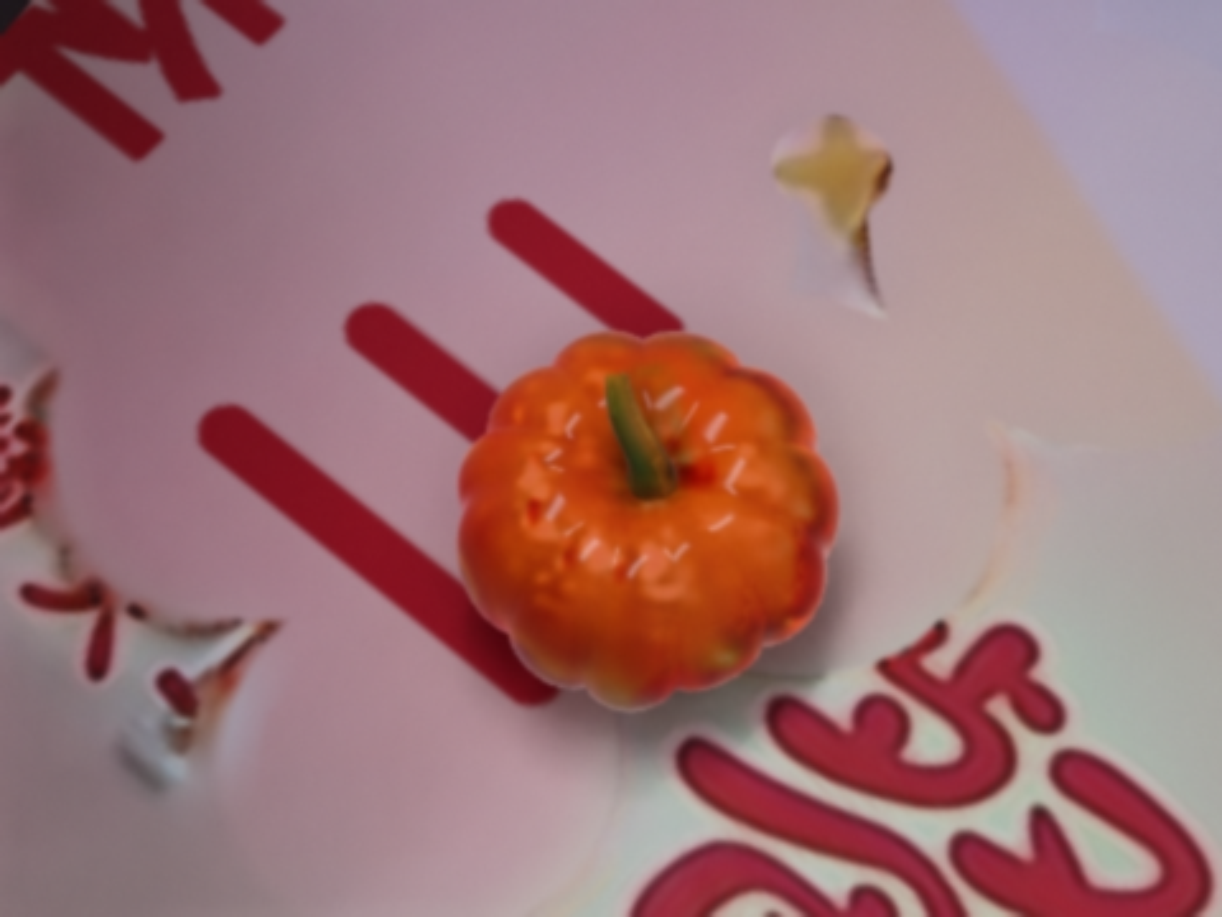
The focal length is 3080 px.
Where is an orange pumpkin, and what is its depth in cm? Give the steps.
Pixel: (711, 554)
Edges: (489, 618), (807, 406)
Apparent span = sqrt((807 - 489)^2 + (618 - 406)^2) = 382 px
Real span ≈ 8.7 cm
Distance = focal length * real span / apparent span = 3080 * 8.7 / 382 = 70.1 cm
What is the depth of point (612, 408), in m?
0.674
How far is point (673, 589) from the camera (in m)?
0.676
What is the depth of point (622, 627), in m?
0.675
